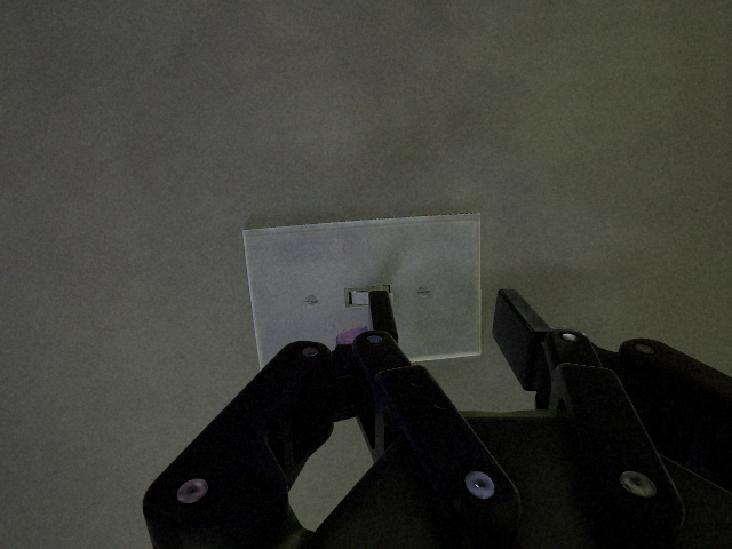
Q1. distance camera the spot at (384, 328)
A1. Approx. 0.130 metres

Q2. Compare the spot at (540, 509) with the spot at (498, 328): which one is closer to the camera?
A2. The spot at (540, 509)

Q3. Quick one: depth of the spot at (436, 491)?
A3. Approx. 0.069 metres

Q4. what depth is the spot at (204, 475) at
A4. Approx. 0.073 metres

Q5. Camera distance of the spot at (236, 514)?
A5. Approx. 0.067 metres

Q6. From this vantage point, how far off is the spot at (491, 443)?
A6. Approx. 0.084 metres

Q7. What's the 3D distance the spot at (436, 491) to the spot at (491, 443)?
A7. Approx. 0.020 metres

Q8. Between the spot at (384, 328) and the spot at (498, 328), what's the distance?
A8. Approx. 0.054 metres

